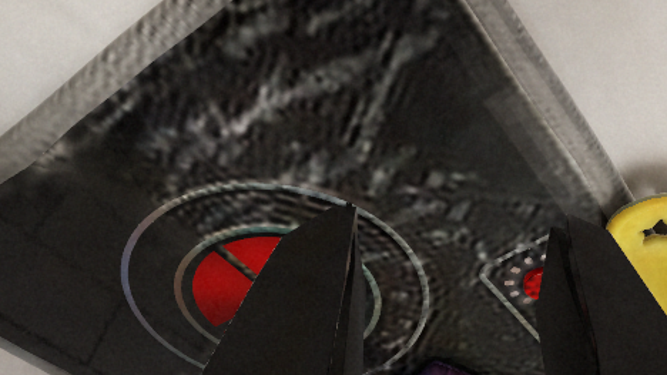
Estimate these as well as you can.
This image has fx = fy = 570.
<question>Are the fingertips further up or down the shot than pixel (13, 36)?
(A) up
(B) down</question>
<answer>B</answer>
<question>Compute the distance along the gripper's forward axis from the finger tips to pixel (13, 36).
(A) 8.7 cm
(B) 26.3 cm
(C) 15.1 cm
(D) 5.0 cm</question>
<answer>D</answer>
